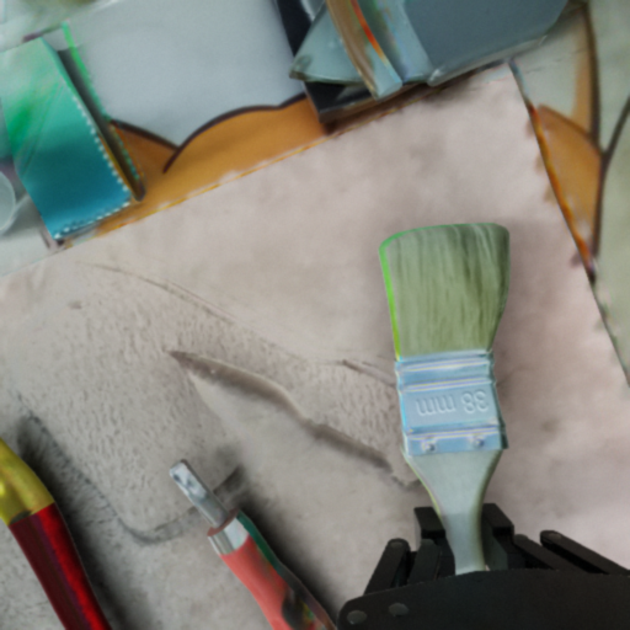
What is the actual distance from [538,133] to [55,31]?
0.207 meters

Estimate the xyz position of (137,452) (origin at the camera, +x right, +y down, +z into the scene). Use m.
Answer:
(-0.075, 0.058, 0.203)

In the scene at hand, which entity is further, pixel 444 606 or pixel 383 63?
pixel 383 63

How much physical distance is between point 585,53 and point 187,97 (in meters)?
0.166

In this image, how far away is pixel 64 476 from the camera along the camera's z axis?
0.205 m

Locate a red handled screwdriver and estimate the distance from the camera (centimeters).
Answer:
(297, 606), 18.8 centimeters

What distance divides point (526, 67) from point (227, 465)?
0.207m

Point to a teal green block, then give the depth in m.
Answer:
(63, 185), 0.199 m

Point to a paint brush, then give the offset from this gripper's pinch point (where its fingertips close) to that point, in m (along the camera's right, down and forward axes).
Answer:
(439, 297), offset (-0.010, -0.086, -0.016)

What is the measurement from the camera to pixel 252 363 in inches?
7.92

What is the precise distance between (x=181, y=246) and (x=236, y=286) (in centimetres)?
2.8

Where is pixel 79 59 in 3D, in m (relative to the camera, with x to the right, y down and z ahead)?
(-0.100, -0.108, 0.205)

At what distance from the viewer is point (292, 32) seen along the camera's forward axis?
0.184m

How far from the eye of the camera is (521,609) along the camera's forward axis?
11.2 centimetres

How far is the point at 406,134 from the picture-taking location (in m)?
0.198

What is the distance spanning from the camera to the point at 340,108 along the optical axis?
18.9 centimetres

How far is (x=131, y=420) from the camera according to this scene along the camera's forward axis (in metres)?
0.203

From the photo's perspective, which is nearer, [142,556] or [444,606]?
[444,606]

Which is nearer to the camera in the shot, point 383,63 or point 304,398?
point 383,63

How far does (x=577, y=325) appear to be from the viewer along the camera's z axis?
197 millimetres
